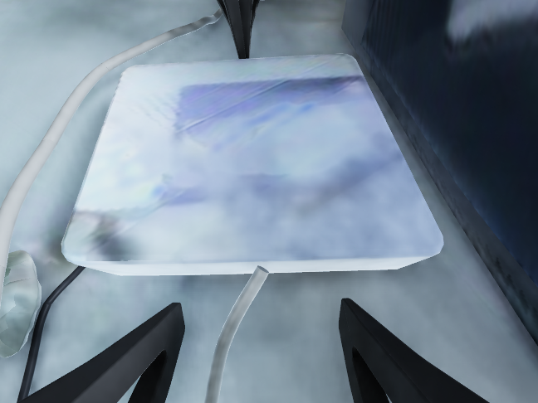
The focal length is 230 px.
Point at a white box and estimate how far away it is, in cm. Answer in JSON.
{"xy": [320, 200], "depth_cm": 9.2}
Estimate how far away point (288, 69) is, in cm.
12.8
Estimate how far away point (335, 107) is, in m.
0.115
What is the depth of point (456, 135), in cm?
11.2
